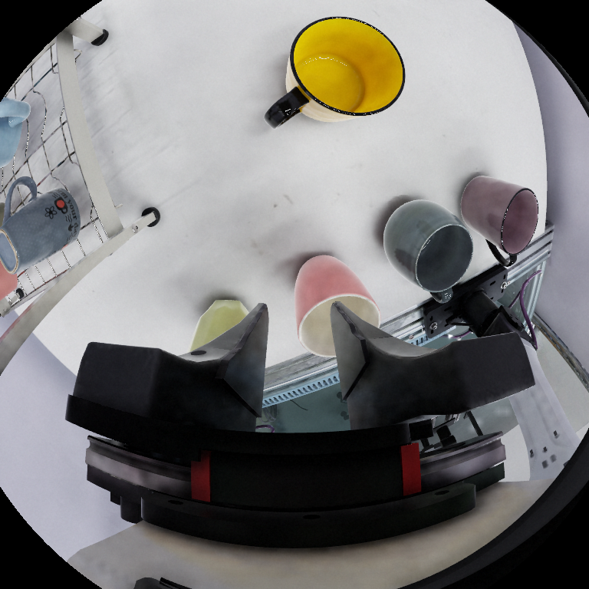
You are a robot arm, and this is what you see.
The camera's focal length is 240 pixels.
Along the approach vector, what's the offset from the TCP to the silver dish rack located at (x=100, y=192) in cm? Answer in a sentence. Moving straight along its axis, the tool tip reaches the level of the silver dish rack after 9.4 cm.
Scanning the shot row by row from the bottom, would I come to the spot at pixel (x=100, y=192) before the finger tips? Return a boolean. False.
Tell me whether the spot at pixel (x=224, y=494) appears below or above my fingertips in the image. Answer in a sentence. The spot at pixel (x=224, y=494) appears below the fingertips in the image.
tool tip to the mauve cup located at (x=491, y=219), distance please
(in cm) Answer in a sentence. Measured at the fingertips, my distance to the mauve cup located at (x=491, y=219) is 25.6 cm.
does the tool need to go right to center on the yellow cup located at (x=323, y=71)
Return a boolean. true
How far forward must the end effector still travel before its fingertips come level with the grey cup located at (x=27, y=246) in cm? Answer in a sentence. Along the gripper's pointing direction, the grey cup located at (x=27, y=246) lies ahead of the fingertips by 2.3 cm.
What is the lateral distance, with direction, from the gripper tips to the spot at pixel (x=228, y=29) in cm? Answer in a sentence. Measured sideways from the fingers, the position of the spot at pixel (x=228, y=29) is 6.8 cm left.
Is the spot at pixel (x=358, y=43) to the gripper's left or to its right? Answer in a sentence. Relative to the end effector, the spot at pixel (x=358, y=43) falls on the right.
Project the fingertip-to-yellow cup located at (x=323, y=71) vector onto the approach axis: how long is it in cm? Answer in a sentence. Moving straight along its axis, the tool tip reaches the level of the yellow cup located at (x=323, y=71) after 20.0 cm.
